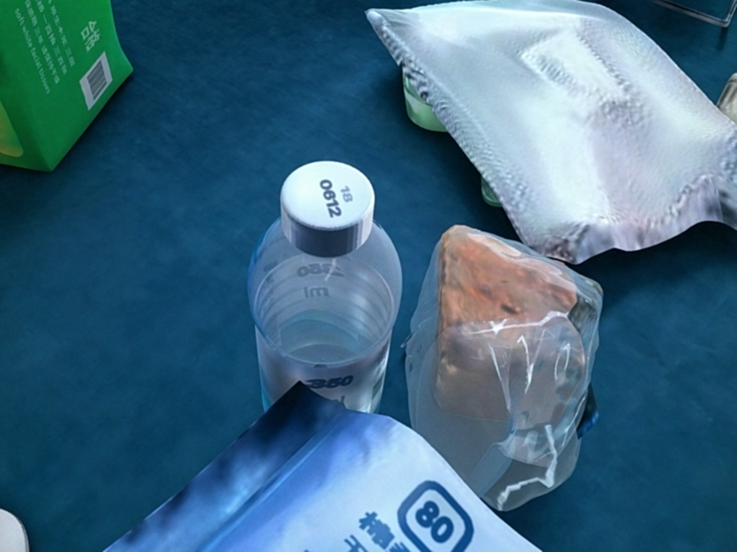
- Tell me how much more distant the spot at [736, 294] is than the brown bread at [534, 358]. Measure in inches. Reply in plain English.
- Close to 5.0 inches.
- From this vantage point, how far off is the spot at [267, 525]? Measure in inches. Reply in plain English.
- It's 10.6 inches away.
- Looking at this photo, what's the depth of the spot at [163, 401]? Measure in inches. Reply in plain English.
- Looks like 15.4 inches.
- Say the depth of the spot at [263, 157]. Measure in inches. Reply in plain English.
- Roughly 19.4 inches.
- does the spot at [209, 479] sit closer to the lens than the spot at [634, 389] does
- Yes.
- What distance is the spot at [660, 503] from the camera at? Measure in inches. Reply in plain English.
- Estimated at 14.8 inches.
